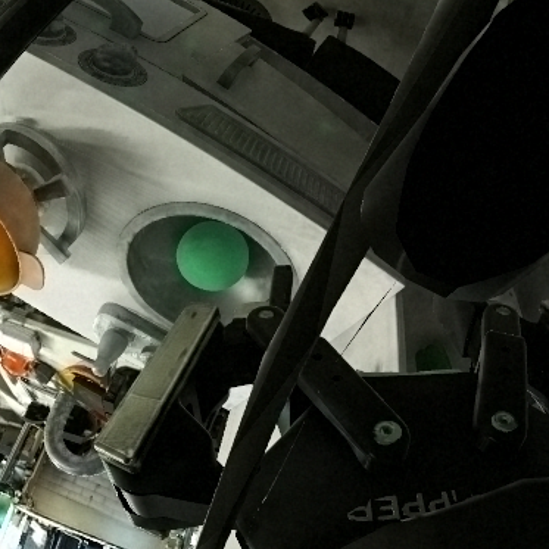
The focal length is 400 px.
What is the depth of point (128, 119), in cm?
24.4
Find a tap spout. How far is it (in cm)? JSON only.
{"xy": [78, 464], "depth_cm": 31.1}
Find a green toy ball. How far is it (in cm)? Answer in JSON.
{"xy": [211, 250], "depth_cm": 32.4}
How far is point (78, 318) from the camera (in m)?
0.421
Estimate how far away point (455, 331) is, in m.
0.139
